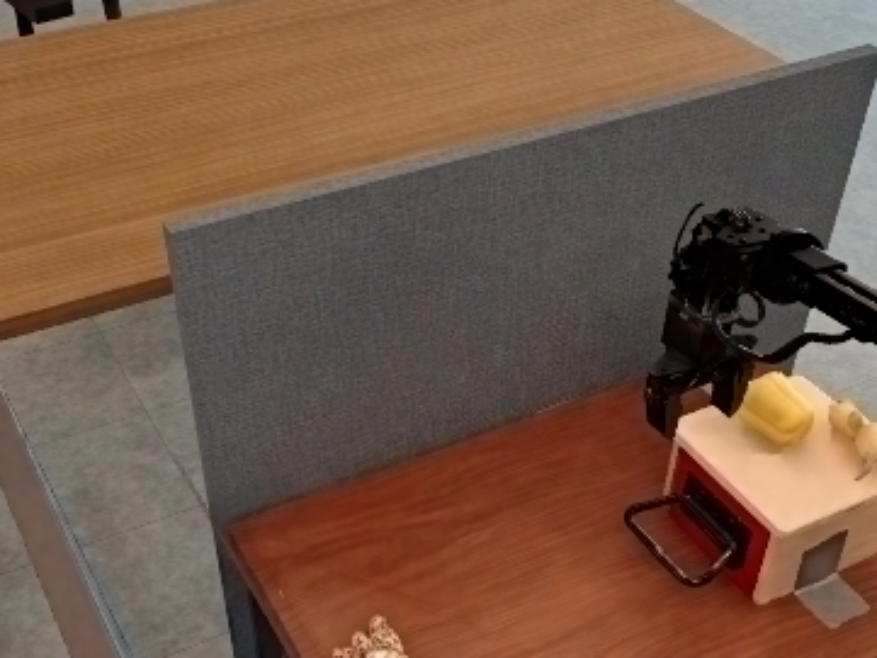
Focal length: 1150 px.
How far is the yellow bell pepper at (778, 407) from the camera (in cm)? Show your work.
Real size ~ 4.4 cm
Endpoints: (757, 429), (795, 391)
Size in the image = sqrt((795 - 757)**2 + (429 - 391)**2) = 54 px
Distance = focal length * real size / size in the image = 1150 * 4.4 / 54 = 93.7 cm
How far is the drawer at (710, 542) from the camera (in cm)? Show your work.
Real size ~ 10.8 cm
Endpoints: (663, 498), (755, 585)
Size in the image = sqrt((755 - 663)**2 + (585 - 498)**2) = 127 px
Distance = focal length * real size / size in the image = 1150 * 10.8 / 127 = 97.8 cm
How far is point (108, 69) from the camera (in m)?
1.72
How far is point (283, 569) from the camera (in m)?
1.00
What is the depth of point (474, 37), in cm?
181.8
